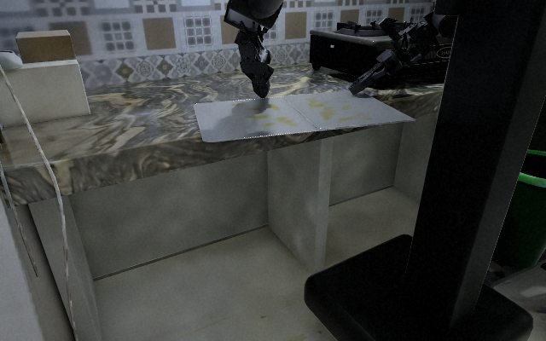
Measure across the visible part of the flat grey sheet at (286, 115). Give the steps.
Real span ≈ 56.5 cm
Opposite edges: (198, 123), (389, 106)
Apparent span = √((389 - 198)² + (123 - 106)²) = 192 px
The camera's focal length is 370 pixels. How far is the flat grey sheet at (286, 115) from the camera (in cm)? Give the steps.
Depth = focal length · real span / apparent span = 370 · 56.5 / 192 = 108.9 cm
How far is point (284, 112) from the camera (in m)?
1.070
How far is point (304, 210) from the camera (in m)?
1.625
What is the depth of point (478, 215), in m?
0.931
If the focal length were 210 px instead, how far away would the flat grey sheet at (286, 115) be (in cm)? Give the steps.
Depth = focal length · real span / apparent span = 210 · 56.5 / 192 = 61.8 cm
